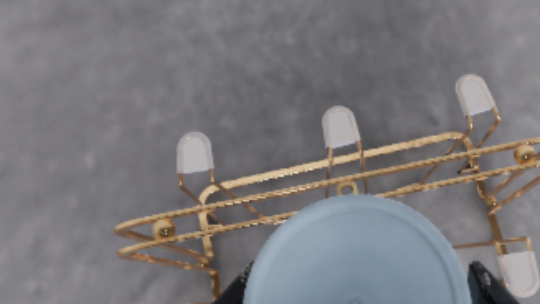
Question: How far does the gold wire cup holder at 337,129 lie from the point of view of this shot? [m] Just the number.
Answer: 0.281

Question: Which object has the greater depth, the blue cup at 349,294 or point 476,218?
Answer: point 476,218

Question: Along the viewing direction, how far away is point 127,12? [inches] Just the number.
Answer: 19.4

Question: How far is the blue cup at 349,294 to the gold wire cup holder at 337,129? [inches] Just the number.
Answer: 6.4

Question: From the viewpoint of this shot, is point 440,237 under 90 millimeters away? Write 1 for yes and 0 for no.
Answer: 0

